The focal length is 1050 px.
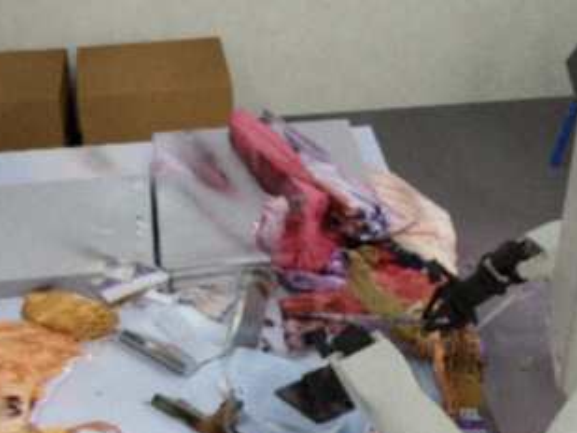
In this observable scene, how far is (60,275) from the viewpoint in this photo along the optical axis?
7.534ft

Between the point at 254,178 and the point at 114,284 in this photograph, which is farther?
the point at 254,178

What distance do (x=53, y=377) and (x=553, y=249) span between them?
3.280ft

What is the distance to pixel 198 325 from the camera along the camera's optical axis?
2.189 metres

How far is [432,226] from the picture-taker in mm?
2406

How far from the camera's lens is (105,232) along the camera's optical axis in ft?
7.980

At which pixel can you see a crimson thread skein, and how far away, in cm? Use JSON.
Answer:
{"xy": [279, 236], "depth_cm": 225.1}

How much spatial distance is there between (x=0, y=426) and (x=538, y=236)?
1.055 m

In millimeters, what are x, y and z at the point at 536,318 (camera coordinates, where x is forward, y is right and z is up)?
(3283, 771, -316)

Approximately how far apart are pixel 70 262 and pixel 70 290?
0.208ft

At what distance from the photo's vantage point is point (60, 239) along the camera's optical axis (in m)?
2.408

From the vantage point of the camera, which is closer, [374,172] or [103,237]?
[103,237]

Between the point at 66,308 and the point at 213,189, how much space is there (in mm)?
507

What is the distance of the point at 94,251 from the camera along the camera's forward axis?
2371 mm

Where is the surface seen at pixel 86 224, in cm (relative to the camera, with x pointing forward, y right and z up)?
(245.8, -47.2, -2.0)

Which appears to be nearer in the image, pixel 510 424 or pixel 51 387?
pixel 51 387

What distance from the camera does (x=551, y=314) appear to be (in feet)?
5.699

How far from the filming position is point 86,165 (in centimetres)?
277.9
